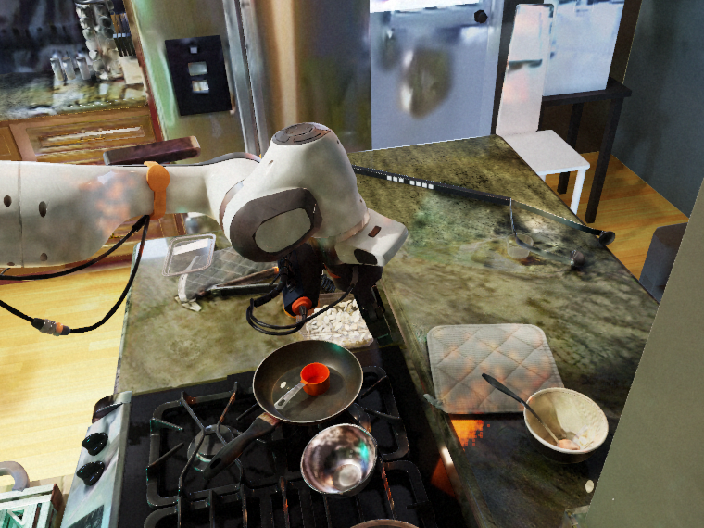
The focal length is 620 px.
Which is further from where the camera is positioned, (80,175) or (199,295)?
(199,295)

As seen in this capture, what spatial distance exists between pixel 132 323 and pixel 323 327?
447 millimetres

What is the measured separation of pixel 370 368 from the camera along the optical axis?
1.237m

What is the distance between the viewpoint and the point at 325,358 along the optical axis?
1.204 meters

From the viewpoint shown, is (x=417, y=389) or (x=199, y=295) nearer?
(x=417, y=389)

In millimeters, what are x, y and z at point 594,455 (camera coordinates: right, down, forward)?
(351, 277, 892)

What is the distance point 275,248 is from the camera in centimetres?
72.7

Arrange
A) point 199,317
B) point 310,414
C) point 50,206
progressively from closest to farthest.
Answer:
point 50,206 → point 310,414 → point 199,317

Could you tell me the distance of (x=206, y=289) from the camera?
1467mm

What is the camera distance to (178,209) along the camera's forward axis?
0.789 meters

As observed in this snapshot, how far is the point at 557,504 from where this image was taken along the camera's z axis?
833 millimetres

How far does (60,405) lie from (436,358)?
1.924 metres

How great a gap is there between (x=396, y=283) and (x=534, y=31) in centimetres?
172.2

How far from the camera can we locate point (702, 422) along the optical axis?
0.462 m

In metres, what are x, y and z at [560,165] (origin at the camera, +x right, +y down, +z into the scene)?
(0.851, -0.402, 2.509)

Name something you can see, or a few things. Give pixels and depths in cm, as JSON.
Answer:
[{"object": "frying pan", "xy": [275, 374], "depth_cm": 118.0}, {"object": "white seat", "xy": [537, 157], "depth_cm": 257.3}, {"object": "grate", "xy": [169, 407], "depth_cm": 118.1}, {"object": "spoon", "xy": [565, 446], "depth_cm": 89.1}]

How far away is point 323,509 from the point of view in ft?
3.356

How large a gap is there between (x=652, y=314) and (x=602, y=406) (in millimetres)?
264
